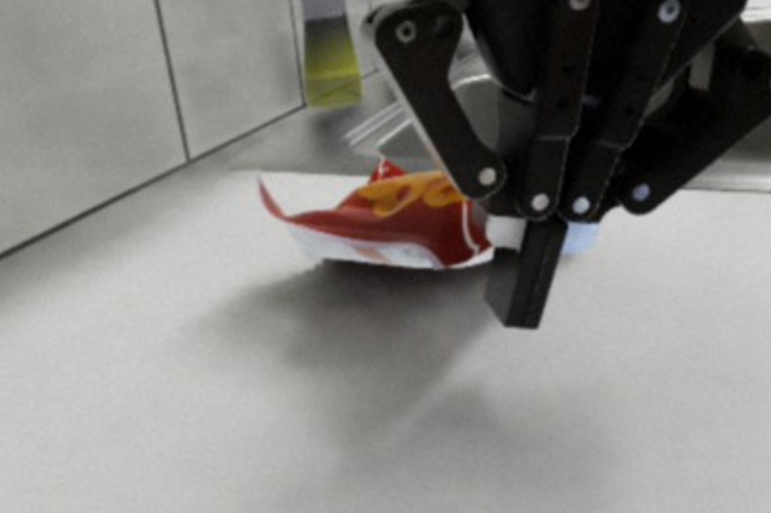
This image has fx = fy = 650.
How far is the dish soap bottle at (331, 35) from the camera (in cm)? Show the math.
Real size ~ 4.9 cm
Edges: (302, 40), (351, 32)
Size in the image = sqrt((351 - 302)**2 + (40 - 32)**2) = 50 px
Depth = focal length * real size / size in the image = 650 * 4.9 / 50 = 63.7 cm
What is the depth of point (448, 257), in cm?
21.4
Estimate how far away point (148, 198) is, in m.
0.461
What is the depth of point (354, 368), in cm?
23.9
